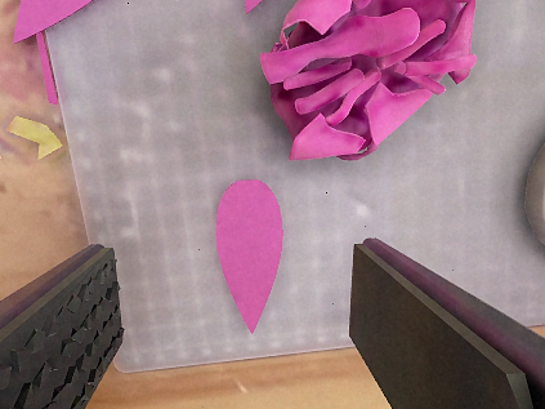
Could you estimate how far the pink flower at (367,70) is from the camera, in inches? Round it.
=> 4 inches
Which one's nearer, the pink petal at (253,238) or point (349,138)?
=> Point (349,138)
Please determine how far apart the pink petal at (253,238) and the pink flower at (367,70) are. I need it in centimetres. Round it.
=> 7 centimetres
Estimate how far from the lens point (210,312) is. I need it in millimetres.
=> 144 millimetres
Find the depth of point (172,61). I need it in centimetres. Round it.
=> 13 centimetres
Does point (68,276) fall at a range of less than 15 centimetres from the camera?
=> Yep
